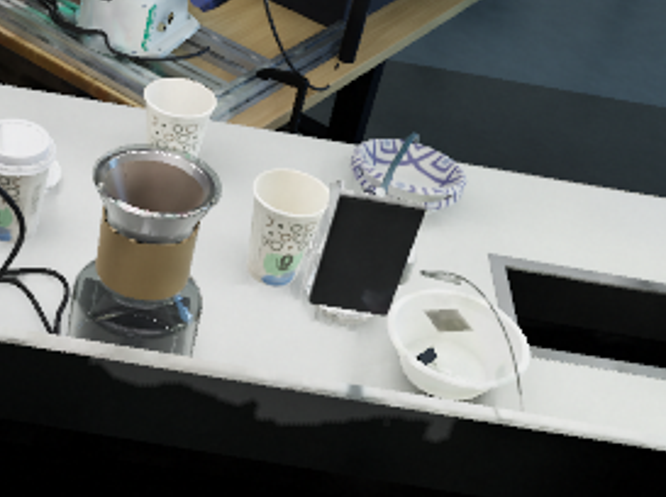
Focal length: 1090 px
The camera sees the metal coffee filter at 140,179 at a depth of 100.7 centimetres.
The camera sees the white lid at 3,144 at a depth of 117.9 centimetres.
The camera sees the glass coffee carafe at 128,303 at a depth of 101.0 centimetres.
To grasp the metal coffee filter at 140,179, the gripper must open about 5.9 centimetres.
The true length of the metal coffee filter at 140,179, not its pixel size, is 10.8 centimetres.
